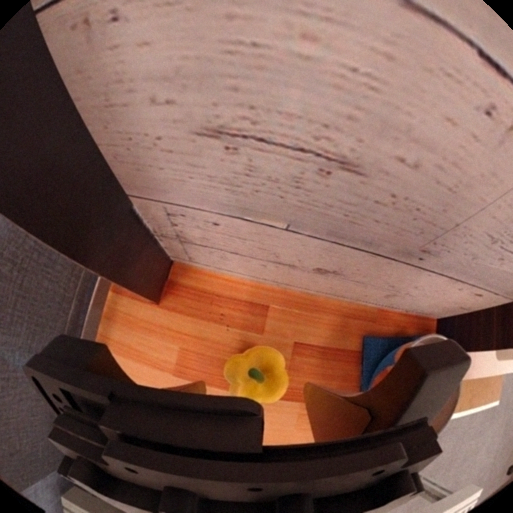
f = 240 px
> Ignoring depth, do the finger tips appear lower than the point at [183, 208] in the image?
yes
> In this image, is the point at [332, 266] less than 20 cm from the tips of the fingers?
yes
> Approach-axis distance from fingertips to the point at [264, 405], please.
3 cm
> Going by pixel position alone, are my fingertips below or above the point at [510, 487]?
above
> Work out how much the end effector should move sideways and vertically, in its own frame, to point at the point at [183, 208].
4 cm to the left, then 12 cm up
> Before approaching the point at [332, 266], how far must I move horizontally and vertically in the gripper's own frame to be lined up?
5 cm to the right, then 8 cm up
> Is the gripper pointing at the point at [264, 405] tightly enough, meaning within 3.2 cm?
no
